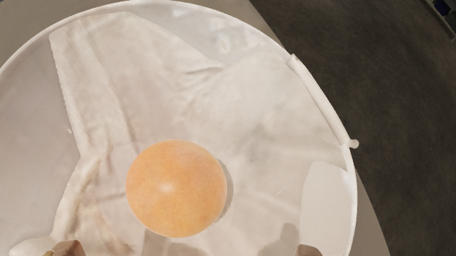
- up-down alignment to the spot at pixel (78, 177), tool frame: 1.0 cm up.
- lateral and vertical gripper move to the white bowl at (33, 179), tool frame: 13.4 cm left and 1.7 cm up.
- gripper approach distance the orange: 3.9 cm.
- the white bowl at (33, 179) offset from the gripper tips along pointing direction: 3.9 cm.
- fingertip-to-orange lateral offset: 0.2 cm right.
